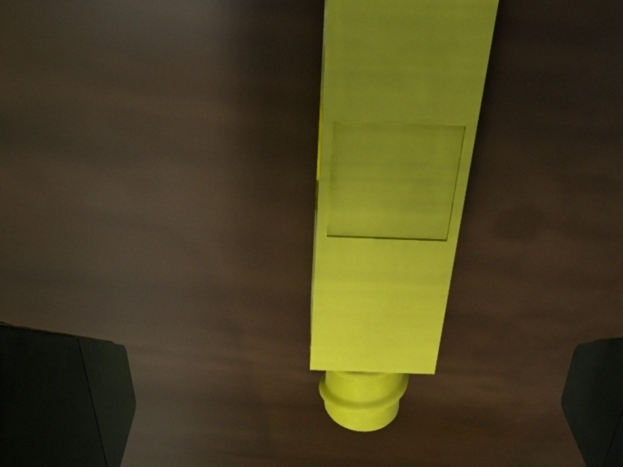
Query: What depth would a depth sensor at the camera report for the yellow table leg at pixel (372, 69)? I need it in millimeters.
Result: 122
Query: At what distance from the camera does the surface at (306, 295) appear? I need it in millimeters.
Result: 184
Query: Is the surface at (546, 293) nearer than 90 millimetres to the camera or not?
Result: Nope
